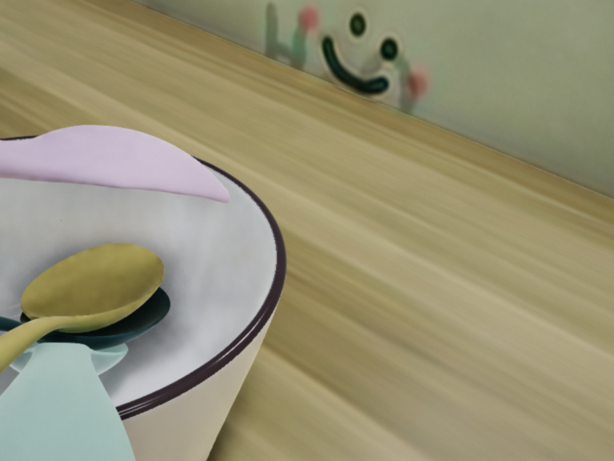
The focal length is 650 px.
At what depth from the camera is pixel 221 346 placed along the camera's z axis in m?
0.19

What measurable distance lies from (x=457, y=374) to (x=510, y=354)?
25 mm

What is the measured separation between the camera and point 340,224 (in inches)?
11.40

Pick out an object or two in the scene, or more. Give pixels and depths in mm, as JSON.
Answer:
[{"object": "yellow spoon", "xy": [97, 280], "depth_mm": 203}, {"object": "pink spoon", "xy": [68, 162], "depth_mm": 140}]

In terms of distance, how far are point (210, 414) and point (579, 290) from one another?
0.615ft

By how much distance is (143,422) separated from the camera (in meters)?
0.12

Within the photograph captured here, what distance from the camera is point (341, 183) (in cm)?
32.0

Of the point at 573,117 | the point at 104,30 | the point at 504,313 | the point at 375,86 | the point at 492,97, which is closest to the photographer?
the point at 504,313

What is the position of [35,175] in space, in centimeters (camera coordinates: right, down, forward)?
(-5.7, -1.2, 13.8)

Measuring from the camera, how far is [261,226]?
176 mm

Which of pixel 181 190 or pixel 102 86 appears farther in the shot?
pixel 102 86

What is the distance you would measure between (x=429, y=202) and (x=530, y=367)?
109 millimetres

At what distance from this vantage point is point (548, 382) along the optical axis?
0.22 metres

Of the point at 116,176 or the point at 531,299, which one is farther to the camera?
the point at 531,299

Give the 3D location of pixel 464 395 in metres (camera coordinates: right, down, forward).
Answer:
(0.051, 0.054, 0.214)

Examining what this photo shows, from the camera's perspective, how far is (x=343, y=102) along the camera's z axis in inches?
15.92

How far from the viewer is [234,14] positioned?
452 mm
